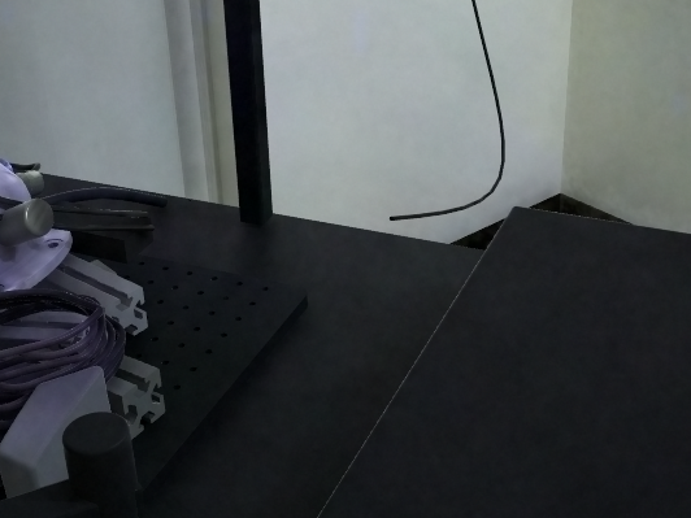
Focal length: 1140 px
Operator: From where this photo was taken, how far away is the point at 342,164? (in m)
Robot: roughly 2.10 m
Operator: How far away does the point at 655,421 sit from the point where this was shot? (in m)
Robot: roughly 0.71 m
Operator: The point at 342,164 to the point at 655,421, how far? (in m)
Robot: roughly 1.44 m
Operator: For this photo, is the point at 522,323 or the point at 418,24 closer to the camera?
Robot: the point at 522,323
